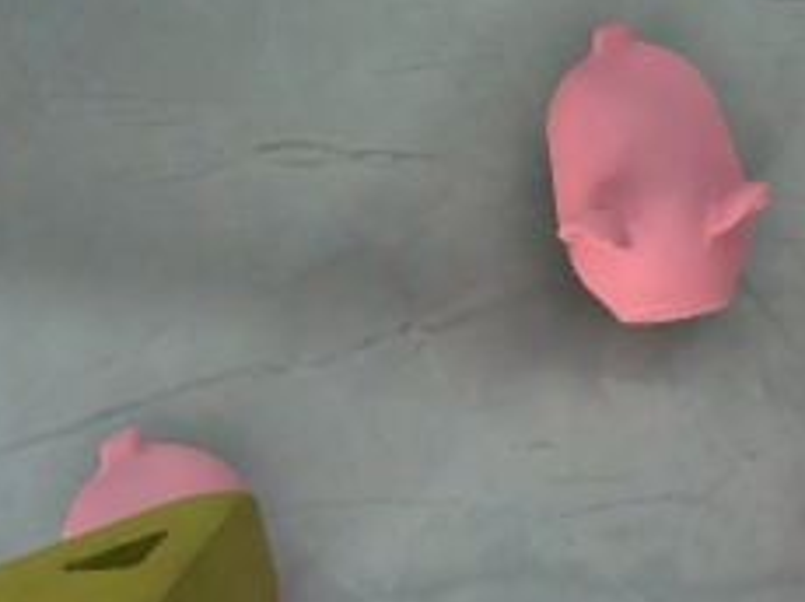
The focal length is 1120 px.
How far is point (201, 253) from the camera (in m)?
0.201
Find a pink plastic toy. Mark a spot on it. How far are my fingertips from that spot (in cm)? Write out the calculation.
Where the fingertips would meet: at (584, 521), depth ≈ 9.4 cm
Pink plastic toy: at (663, 187), depth ≈ 17.1 cm
Forward = object depth - fingertip depth = 17.1 - 9.4 = 7.7 cm
Right of the fingertips ≈ 1.6 cm
Down from the fingertips ≈ -3.1 cm
Total distance = √(forward² + right² + down²) = √(7.7² + 1.6² + (-3.1)²) = 8.5 cm
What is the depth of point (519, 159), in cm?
20.2
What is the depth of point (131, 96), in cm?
20.9
